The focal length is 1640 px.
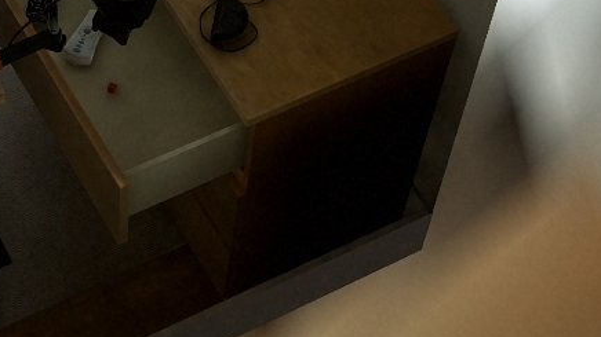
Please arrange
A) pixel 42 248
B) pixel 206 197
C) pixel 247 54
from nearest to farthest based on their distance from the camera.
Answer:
pixel 247 54 < pixel 206 197 < pixel 42 248

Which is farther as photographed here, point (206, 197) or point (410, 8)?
point (206, 197)

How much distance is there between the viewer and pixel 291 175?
3.312 m

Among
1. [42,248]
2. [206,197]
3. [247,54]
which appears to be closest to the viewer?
[247,54]

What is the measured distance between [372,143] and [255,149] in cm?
35.2

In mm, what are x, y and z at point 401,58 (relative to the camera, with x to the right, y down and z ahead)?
(196, -213, 3163)

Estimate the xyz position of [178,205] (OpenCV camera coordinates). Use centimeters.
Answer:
(-27.2, 8.3, 364.4)

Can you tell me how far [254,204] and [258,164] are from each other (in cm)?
15.4

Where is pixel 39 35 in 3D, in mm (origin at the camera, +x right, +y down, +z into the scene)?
(-433, -222, 2699)

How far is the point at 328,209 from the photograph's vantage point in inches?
139.51

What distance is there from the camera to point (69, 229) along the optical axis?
12.299ft

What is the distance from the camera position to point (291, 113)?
10.175 feet

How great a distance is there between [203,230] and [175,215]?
15.9 cm

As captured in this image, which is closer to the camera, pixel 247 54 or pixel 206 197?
pixel 247 54

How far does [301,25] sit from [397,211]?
0.733 metres

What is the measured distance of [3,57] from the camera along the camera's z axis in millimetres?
2654

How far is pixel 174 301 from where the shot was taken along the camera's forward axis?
3.682 m

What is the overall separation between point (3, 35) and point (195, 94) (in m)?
0.409

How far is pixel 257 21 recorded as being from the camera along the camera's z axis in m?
3.158

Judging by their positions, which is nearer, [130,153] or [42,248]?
[130,153]

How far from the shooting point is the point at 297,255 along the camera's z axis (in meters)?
3.646

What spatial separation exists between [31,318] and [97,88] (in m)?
0.628

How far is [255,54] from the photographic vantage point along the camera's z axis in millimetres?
3115
